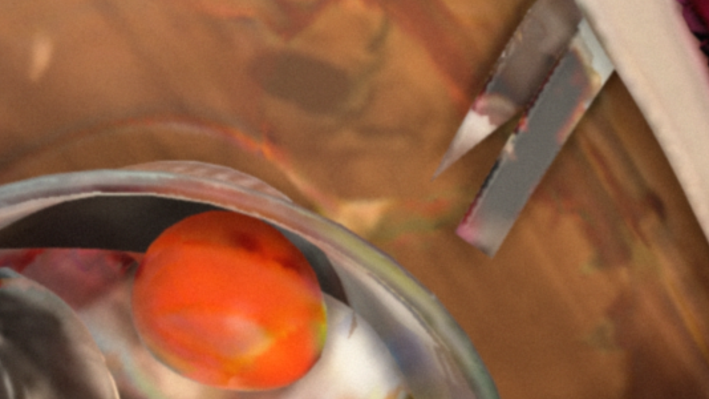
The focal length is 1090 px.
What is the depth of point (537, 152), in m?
0.227
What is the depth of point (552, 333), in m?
0.247
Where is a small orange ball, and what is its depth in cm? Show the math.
Location: (243, 271)
Edges: (134, 276), (327, 325)
Size in the image = √((327 - 134)² + (325 - 276)²) = 199 px
Actual size ≈ 3.1 cm
Depth = focal length · actual size / size in the image = 1090 · 3.1 / 199 = 17.0 cm
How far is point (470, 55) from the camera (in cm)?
22.9
